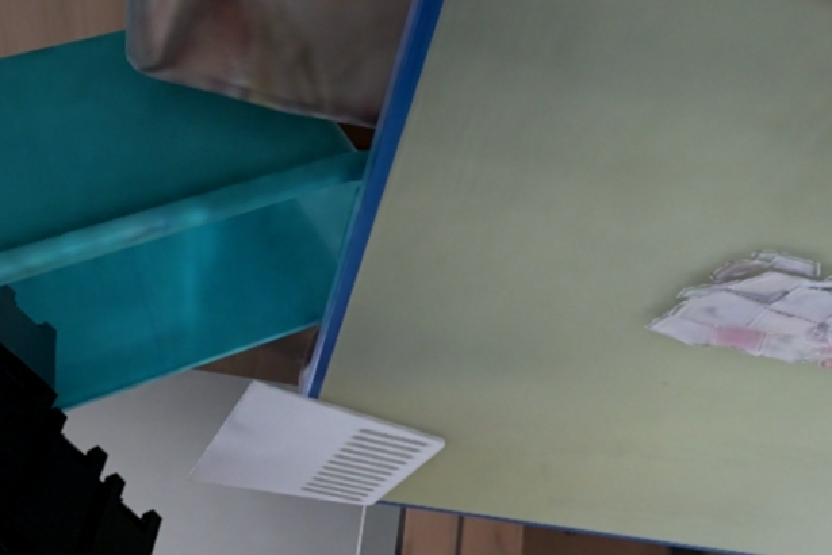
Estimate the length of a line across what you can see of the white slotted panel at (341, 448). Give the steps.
Actual span ~ 12.2 cm
Opposite edges: (219, 430), (426, 461)
Span in pixels = sqrt((426 - 219)**2 + (461 - 430)**2) = 209 px
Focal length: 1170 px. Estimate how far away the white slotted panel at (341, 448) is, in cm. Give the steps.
Distance = focal length * actual span / span in pixels = 1170 * 12.2 / 209 = 68.3 cm
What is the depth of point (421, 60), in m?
0.369
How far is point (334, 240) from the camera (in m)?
0.565
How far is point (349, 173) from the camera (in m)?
0.465
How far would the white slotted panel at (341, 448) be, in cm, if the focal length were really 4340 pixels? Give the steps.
Distance = focal length * actual span / span in pixels = 4340 * 12.2 / 209 = 253.3 cm
